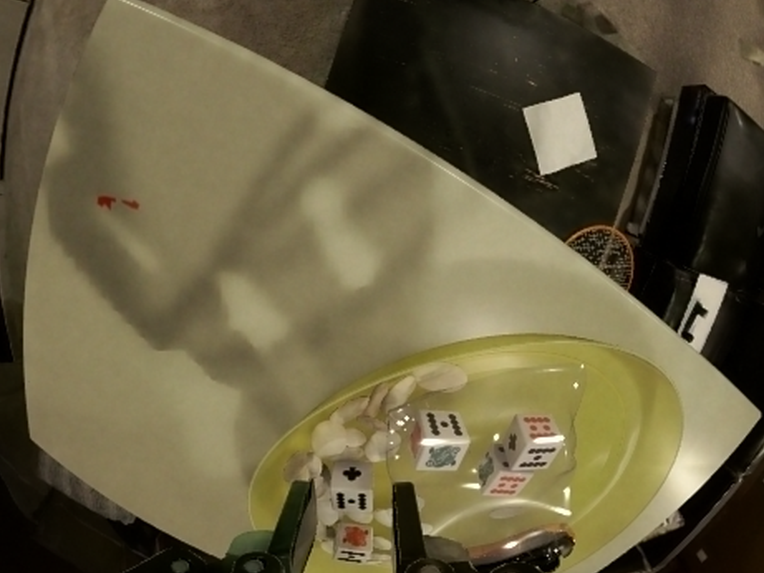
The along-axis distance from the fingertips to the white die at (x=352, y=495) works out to 7 millimeters.
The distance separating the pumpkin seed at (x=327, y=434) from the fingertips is 26 millimeters.
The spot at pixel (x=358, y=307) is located 70 millimeters from the end effector's fingertips.
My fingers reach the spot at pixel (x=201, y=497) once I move 81 millimeters to the left, 39 millimeters down and 34 millimeters forward.
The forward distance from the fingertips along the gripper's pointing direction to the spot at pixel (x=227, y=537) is 44 millimeters.
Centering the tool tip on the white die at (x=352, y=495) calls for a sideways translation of 1 millimeter to the left.
